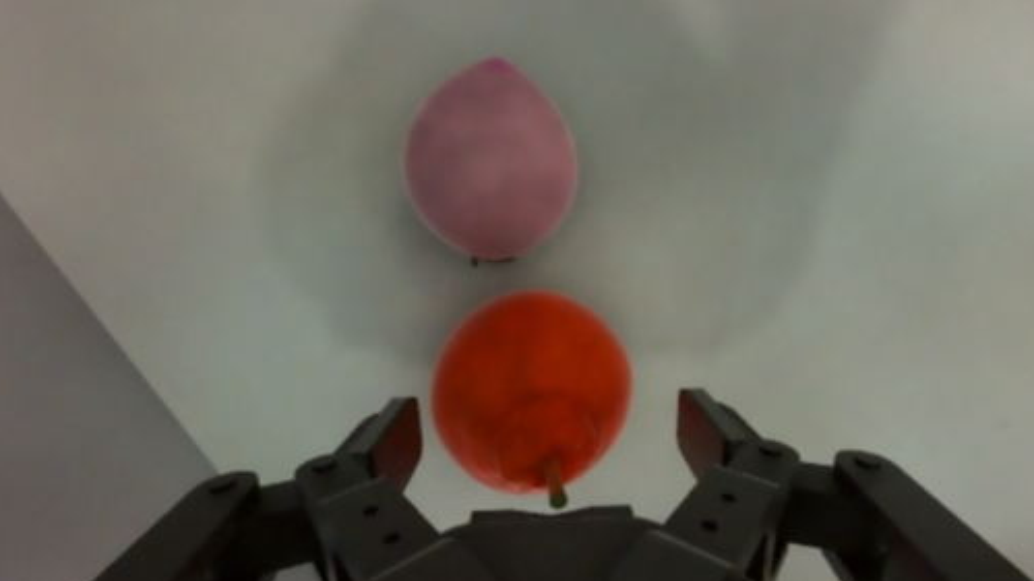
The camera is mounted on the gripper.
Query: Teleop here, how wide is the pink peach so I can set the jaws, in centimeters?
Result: about 6.1 centimetres
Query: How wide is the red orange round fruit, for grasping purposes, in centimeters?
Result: about 7.6 centimetres
